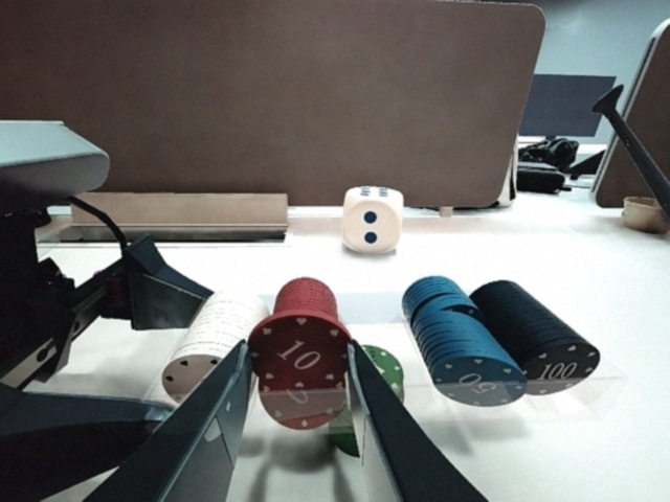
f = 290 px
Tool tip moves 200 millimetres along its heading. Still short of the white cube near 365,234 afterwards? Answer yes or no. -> Yes.
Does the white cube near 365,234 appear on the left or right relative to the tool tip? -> Right.
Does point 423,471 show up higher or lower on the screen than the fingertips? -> Lower.
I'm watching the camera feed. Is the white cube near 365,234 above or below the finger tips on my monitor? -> Above.
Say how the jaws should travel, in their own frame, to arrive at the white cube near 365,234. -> 71 millimetres to the right; 90 millimetres down; 283 millimetres forward.
